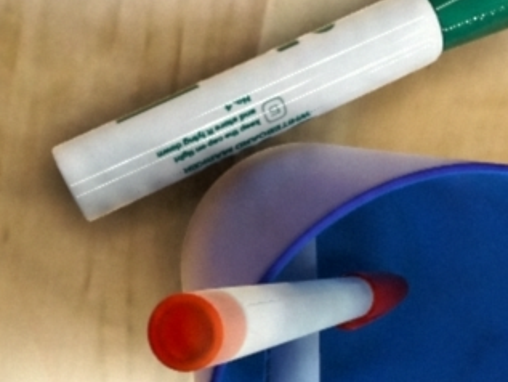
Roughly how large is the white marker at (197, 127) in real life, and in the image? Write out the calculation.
True size ~ 9.1 cm
Edge pixels: (67, 186), (437, 20)
Size in the image = sqrt((437 - 67)**2 + (186 - 20)**2) = 406 px
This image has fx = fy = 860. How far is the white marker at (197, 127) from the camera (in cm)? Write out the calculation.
Depth = focal length * true size / size in the image = 860 * 9.1 / 406 = 19.3 cm
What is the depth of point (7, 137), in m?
0.197
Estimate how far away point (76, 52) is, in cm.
19.5
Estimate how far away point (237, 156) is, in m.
0.212
